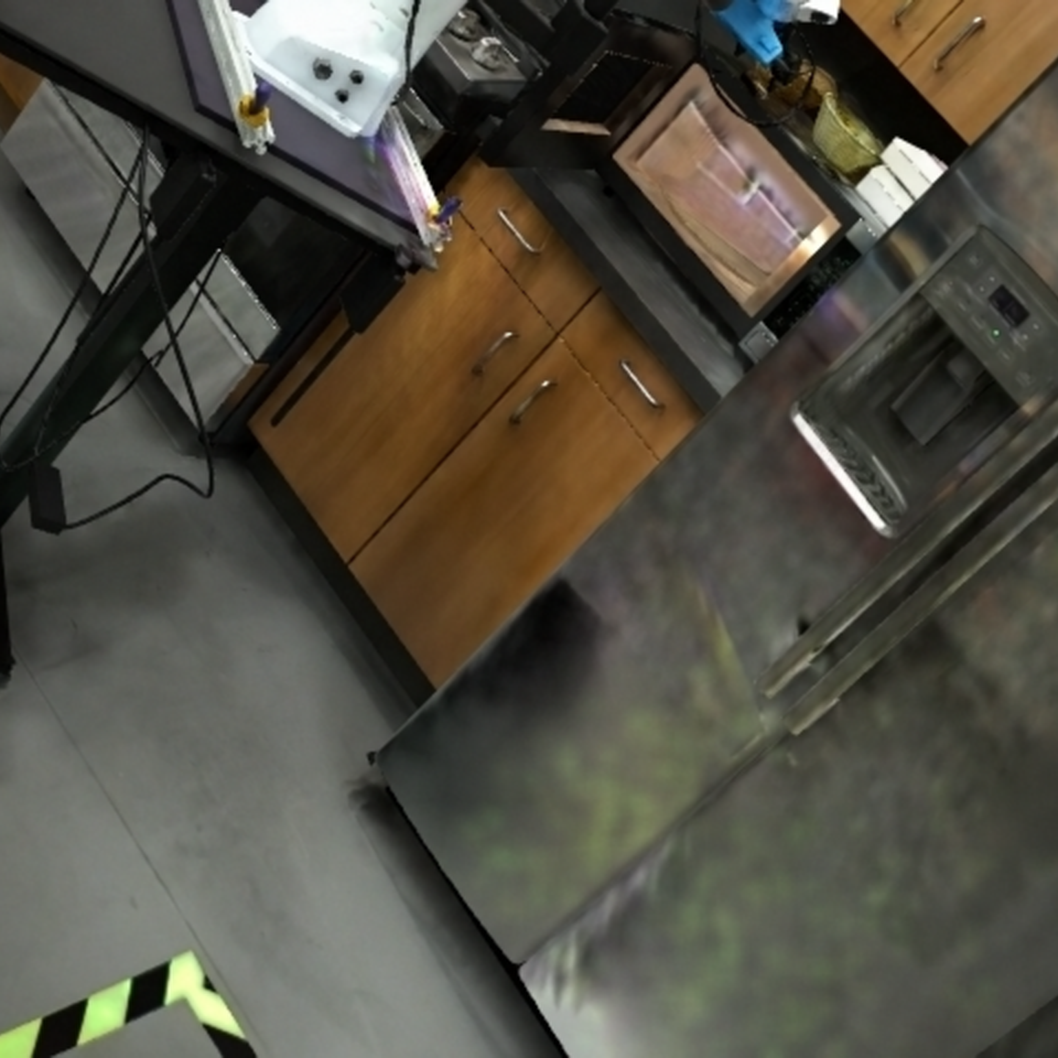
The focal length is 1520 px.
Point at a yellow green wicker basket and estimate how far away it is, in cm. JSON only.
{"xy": [858, 150], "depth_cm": 259.4}
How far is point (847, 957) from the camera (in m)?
2.071
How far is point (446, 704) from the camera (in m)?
2.371
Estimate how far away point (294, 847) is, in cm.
231.2
